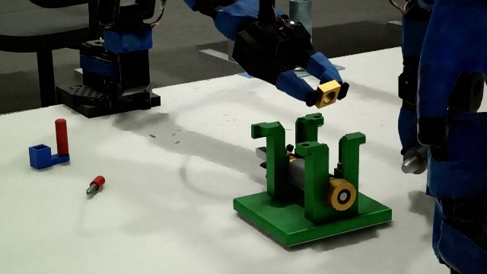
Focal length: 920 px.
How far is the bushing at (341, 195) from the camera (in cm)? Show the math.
Actual size ≈ 2.7 cm
Edge pixels: (325, 189), (354, 200)
Apparent size = sqrt((354 - 325)^2 + (200 - 189)^2) = 31 px
Depth = focal length * actual size / apparent size = 920 * 2.7 / 31 = 80.1 cm
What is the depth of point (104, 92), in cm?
116.2
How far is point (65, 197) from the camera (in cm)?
87.9
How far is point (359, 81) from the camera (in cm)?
128.4
